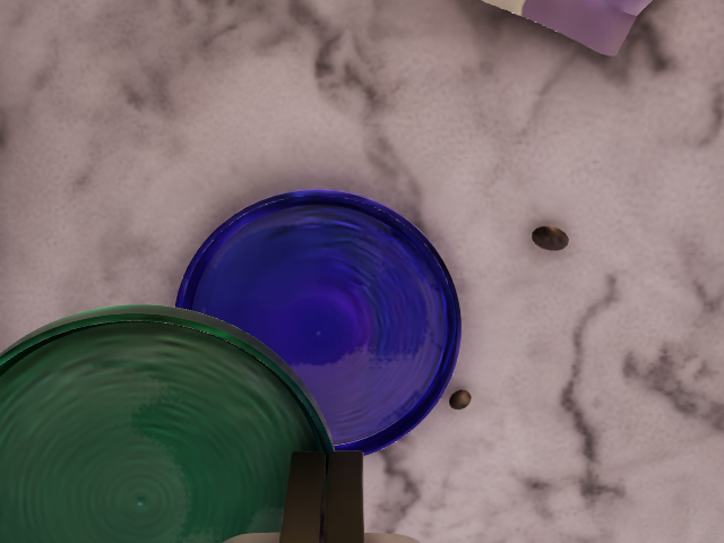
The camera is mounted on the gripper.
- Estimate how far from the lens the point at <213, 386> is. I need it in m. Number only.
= 0.169
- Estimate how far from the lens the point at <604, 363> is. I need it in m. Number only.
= 0.259
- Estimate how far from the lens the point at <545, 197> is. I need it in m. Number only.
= 0.243
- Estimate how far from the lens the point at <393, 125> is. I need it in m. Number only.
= 0.237
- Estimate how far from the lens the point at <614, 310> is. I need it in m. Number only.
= 0.254
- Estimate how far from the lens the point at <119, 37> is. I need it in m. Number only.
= 0.229
